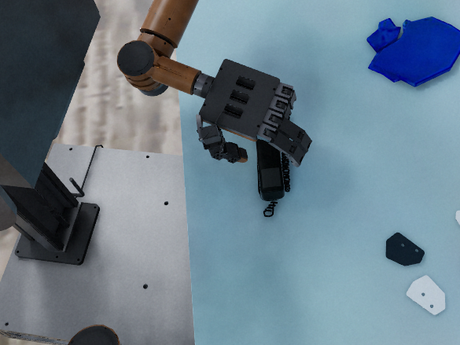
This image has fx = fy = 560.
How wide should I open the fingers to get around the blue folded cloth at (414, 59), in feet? approx. 0.7 ft
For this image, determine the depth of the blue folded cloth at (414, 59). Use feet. approx. 4.3 ft
